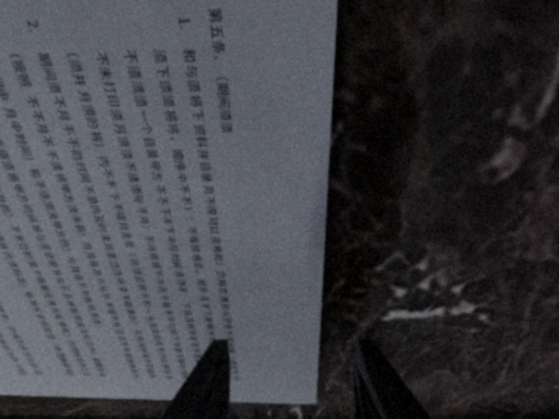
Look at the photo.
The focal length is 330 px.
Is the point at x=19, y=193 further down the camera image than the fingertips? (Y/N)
N

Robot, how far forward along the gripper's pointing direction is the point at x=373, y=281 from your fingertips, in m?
about 0.04 m

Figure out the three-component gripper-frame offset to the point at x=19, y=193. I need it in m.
left by 0.10 m; up by 0.03 m; forward by 0.04 m

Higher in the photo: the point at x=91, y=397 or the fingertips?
the fingertips

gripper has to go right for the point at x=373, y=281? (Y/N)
Y

